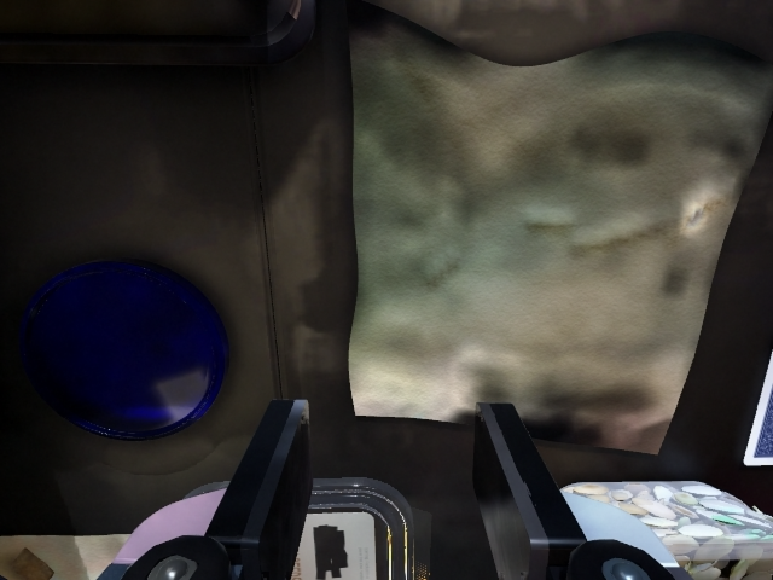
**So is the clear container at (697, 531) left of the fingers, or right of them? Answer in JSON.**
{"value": "right"}

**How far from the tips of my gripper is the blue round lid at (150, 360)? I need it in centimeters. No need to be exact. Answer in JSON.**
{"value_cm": 15}

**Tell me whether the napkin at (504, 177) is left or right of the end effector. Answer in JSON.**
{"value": "right"}

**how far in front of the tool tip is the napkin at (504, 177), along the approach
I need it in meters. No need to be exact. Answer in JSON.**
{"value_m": 0.11}

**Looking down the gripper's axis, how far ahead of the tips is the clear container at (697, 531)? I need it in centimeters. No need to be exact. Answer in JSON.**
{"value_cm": 7}

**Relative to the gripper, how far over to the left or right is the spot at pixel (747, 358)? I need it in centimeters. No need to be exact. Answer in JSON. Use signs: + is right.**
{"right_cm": 18}

